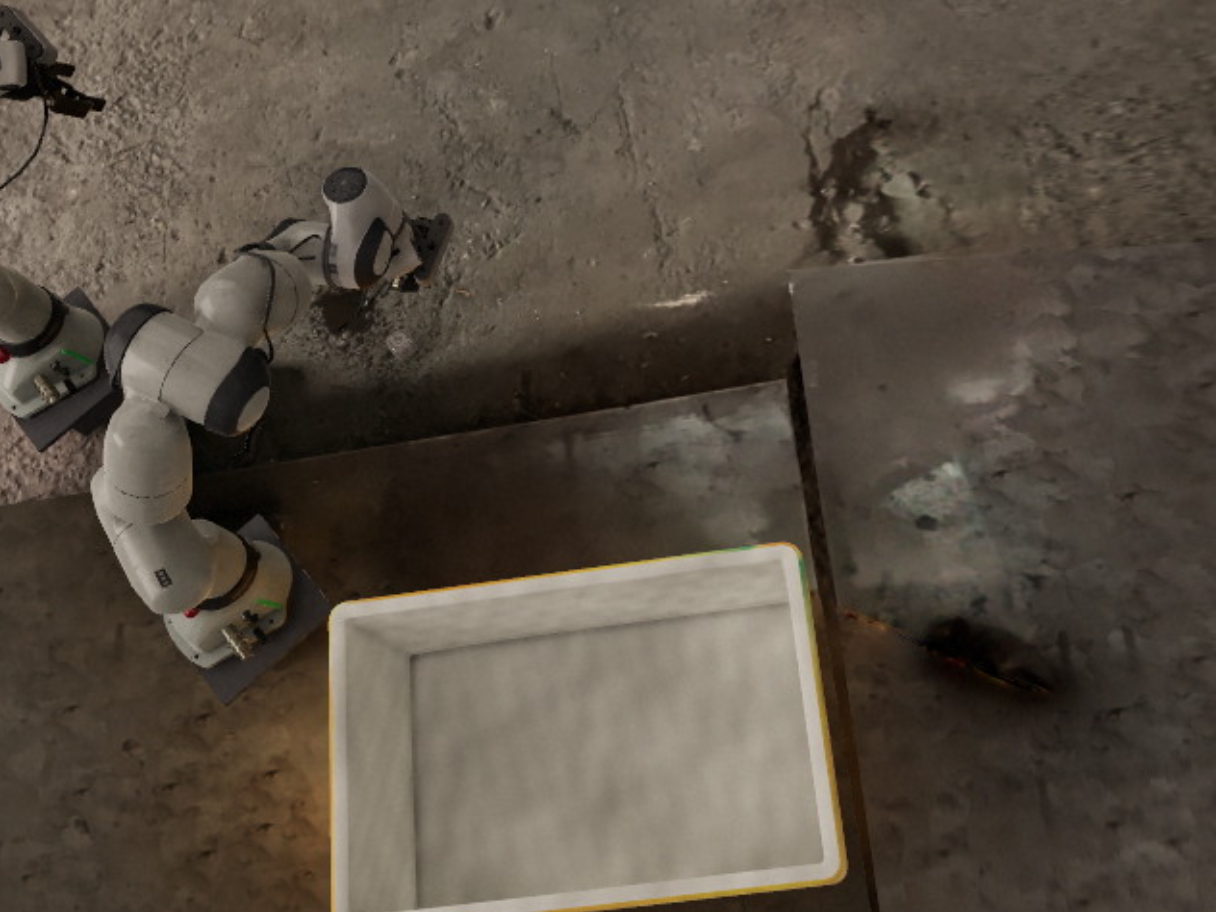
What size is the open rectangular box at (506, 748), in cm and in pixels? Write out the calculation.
True span ≈ 71.2 cm
Endpoints: (331, 769), (824, 711)
Span in pixels = √((824 − 331)² + (769 − 711)²) = 496 px
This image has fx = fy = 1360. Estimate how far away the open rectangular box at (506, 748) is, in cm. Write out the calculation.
Depth = focal length × true span / span in pixels = 1360 × 71.2 / 496 = 195.2 cm
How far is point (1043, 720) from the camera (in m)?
2.166
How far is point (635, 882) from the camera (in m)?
2.111
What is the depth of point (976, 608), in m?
2.235
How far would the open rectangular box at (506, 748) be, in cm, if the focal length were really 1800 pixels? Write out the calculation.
Depth = focal length × true span / span in pixels = 1800 × 71.2 / 496 = 258.4 cm
